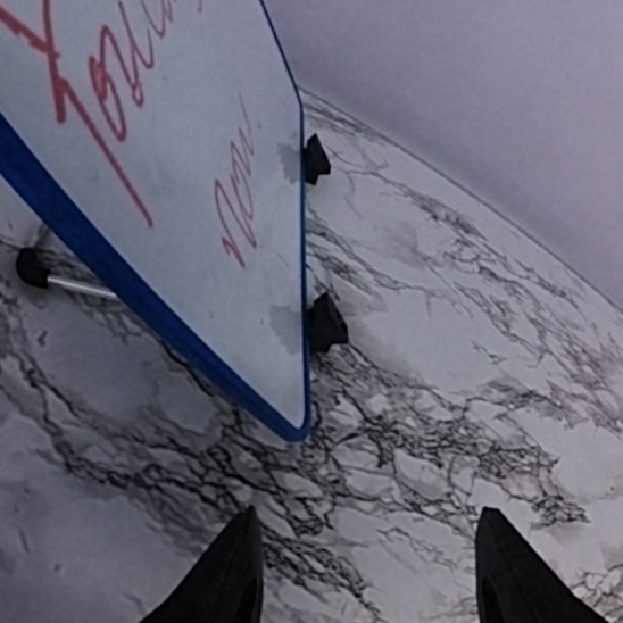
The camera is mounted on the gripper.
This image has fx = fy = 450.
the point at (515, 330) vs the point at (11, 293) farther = the point at (515, 330)
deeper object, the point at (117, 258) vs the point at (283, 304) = the point at (283, 304)
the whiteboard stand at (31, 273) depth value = 0.19 m
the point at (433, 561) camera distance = 0.21 m
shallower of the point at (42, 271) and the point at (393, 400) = the point at (42, 271)
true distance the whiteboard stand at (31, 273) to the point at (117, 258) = 0.14 m
